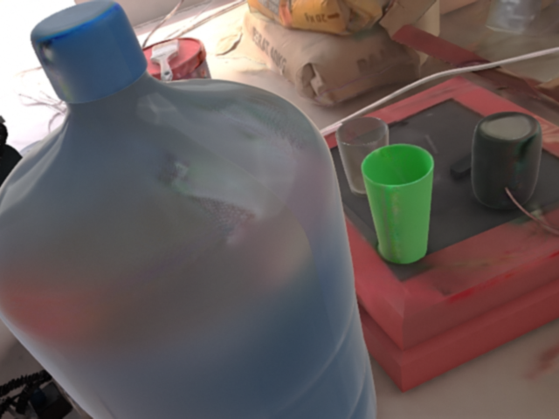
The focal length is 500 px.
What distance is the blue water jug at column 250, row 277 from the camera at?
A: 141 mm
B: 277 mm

B

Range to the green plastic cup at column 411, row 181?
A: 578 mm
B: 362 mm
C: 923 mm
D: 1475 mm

A

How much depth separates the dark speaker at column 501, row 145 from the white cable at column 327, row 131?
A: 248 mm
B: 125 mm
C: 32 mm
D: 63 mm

A

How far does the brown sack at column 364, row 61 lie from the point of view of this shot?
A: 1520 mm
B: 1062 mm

B

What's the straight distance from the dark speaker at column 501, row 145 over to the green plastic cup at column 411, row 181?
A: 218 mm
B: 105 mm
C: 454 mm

B

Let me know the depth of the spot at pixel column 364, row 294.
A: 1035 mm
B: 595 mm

B

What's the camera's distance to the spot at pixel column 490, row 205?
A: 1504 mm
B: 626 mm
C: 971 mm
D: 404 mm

B

